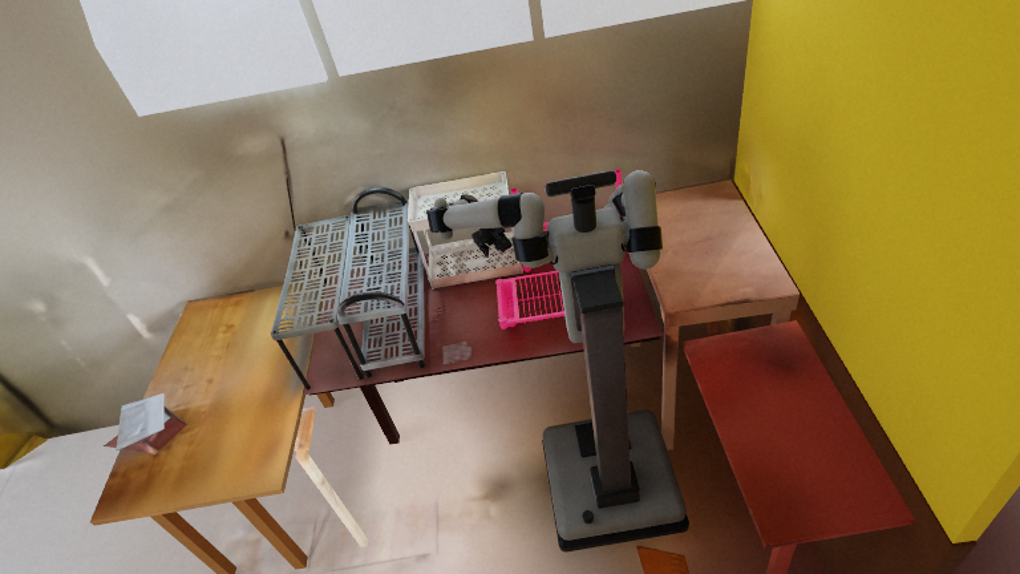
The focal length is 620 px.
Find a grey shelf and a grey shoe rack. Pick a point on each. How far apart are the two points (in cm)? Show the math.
Grey shelf: pixel (283, 302), depth ≈ 210.8 cm
Grey shoe rack: pixel (399, 302), depth ≈ 195.6 cm
Difference in the image plane ≈ 41.7 cm
Depth difference = 210.8 - 195.6 = 15.2 cm
Straight-line distance = √(difference in the image plane² + depth difference²) = √(41.7² + 15.2²) = 44.4 cm
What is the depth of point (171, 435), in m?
2.13
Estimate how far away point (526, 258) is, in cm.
163.9
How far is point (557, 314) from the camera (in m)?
2.18
